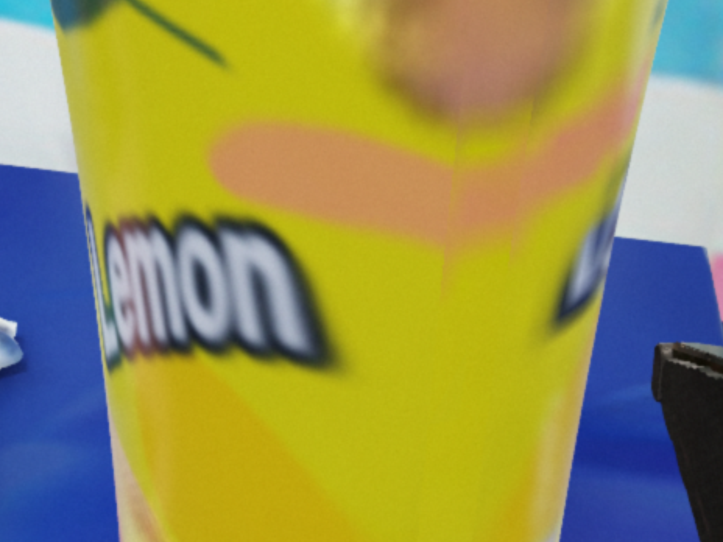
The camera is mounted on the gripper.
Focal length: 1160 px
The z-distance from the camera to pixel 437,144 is 10.1 centimeters.
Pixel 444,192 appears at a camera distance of 10.4 centimeters.
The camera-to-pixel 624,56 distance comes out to 10.8 centimeters.
